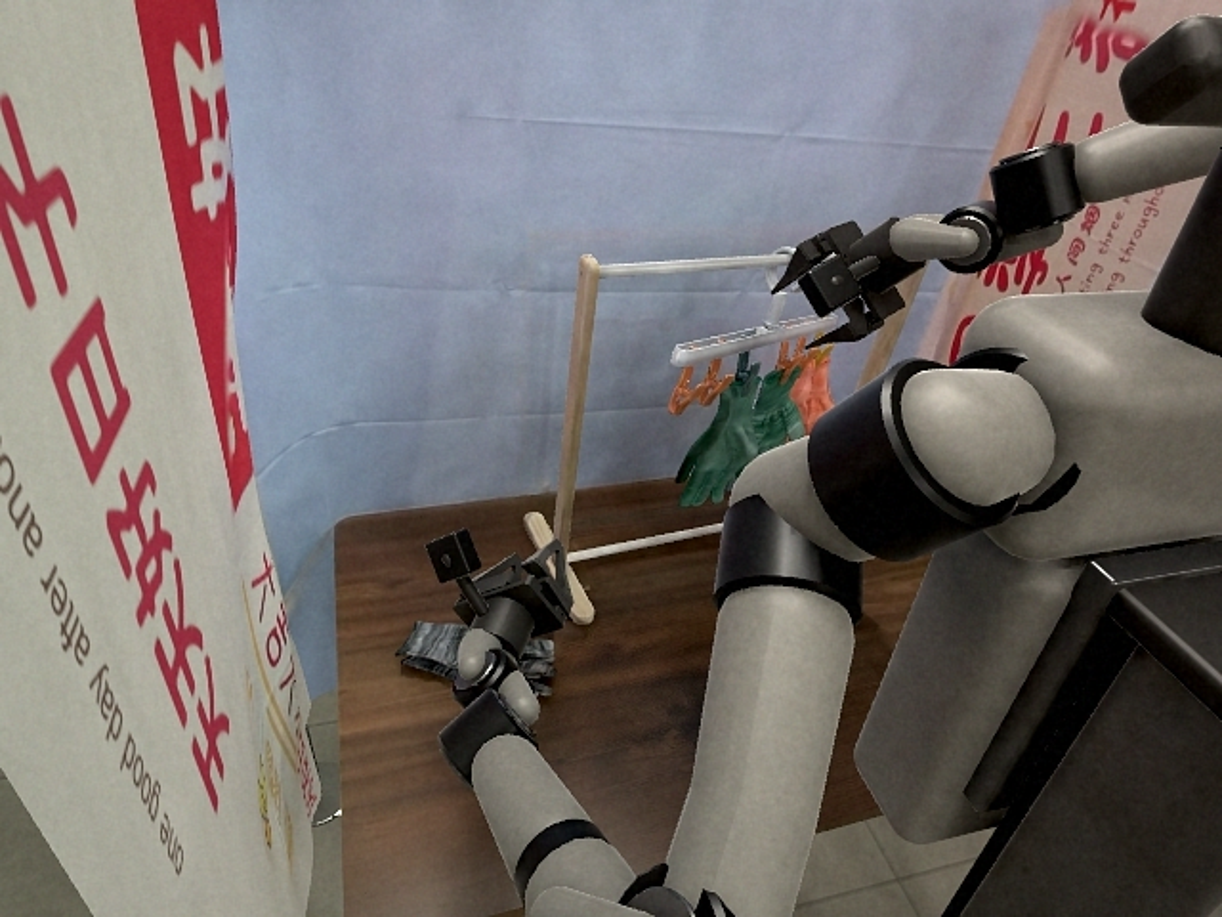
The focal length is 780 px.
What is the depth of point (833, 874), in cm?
152.9
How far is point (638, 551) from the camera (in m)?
1.15
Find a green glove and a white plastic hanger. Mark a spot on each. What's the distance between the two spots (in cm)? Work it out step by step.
Green glove: at (715, 451), depth ≈ 96.4 cm
White plastic hanger: at (802, 327), depth ≈ 98.0 cm
Offset in the image plane ≈ 19.1 cm
Depth offset = 98.0 − 96.4 = 1.6 cm
Total distance = √(offset in the image plane² + depth offset²) = √(19.1² + 1.6²) = 19.2 cm
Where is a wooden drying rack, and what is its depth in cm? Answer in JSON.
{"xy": [581, 350], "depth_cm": 85.1}
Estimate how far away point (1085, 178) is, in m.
0.62
